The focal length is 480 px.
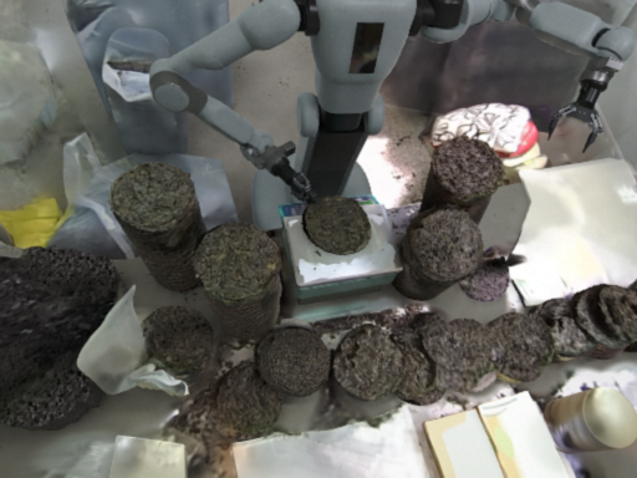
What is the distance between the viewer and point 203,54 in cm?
122.8

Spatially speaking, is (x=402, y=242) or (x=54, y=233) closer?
(x=402, y=242)

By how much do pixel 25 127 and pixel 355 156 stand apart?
1628 millimetres

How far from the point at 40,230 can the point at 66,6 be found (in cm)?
95.6

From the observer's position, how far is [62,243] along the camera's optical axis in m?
2.075

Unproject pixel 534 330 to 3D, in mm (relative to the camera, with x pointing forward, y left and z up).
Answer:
(1514, -681, -288)

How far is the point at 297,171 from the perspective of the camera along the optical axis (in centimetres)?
192.0

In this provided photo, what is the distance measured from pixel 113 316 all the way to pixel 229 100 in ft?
5.641

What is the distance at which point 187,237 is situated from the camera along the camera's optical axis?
1.279 meters

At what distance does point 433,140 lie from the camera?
2.109 metres

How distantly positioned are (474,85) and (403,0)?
1638 millimetres

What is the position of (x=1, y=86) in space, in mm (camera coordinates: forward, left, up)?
(2313, 1526, 734)

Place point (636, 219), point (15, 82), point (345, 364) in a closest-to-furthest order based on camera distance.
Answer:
point (345, 364)
point (636, 219)
point (15, 82)

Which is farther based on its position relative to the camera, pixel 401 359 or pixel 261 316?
pixel 401 359

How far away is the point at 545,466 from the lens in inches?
53.32

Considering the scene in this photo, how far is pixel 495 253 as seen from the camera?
5.493ft

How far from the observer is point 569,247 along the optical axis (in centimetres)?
174.3
